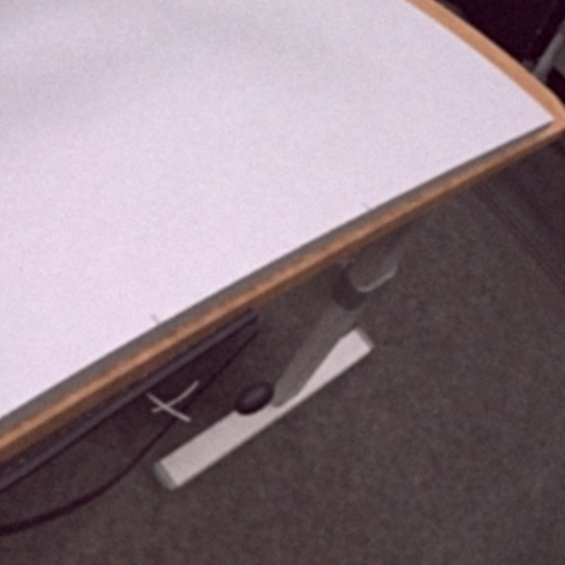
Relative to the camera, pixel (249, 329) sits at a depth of 95.9 centimeters.
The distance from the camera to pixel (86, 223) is 22.1 centimeters.
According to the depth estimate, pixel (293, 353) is 95.4 centimeters from the camera.
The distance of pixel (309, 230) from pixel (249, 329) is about 72.3 centimeters.
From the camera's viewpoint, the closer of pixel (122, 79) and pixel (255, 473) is pixel (122, 79).
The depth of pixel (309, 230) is 24.8 centimeters.
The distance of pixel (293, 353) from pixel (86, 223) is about 75.7 centimeters.
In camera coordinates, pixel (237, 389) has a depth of 88.7 centimeters.
